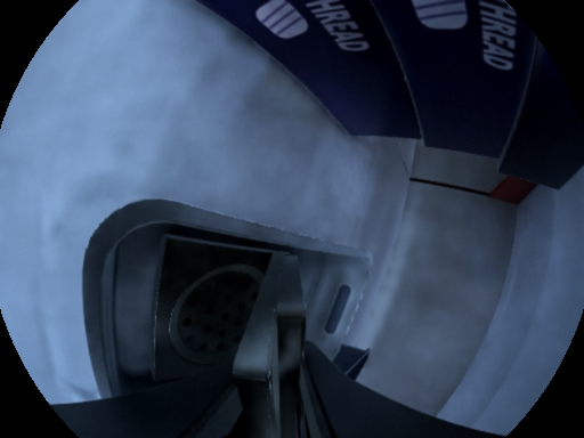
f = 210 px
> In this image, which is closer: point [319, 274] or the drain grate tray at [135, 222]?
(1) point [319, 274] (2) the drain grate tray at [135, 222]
(2)
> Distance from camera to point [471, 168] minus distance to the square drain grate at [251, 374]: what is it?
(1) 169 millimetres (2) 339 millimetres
(2)
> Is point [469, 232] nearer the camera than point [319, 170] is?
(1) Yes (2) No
(2)
